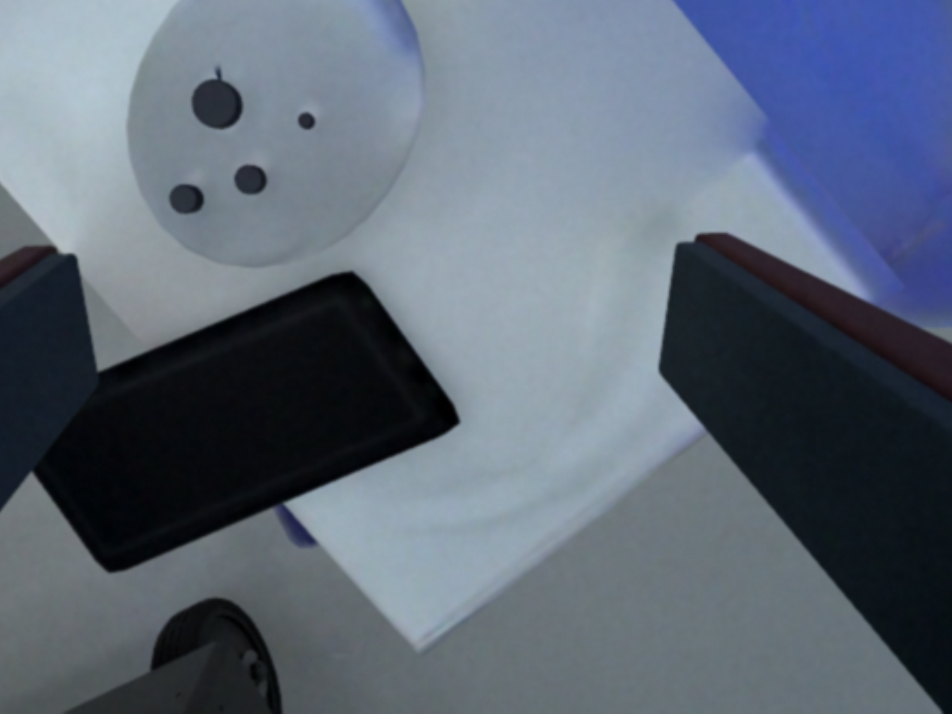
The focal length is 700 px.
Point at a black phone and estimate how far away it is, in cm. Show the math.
Pixel: (188, 421)
Opposite edges: (50, 497), (410, 344)
Size in the image = √((410 − 50)² + (497 − 344)²) = 391 px
True size ≈ 13.7 cm
Distance = focal length × true size ÷ size in the image = 700 × 13.7 ÷ 391 = 24.5 cm
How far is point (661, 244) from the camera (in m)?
0.229
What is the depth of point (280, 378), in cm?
23.3
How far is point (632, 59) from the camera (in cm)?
22.1
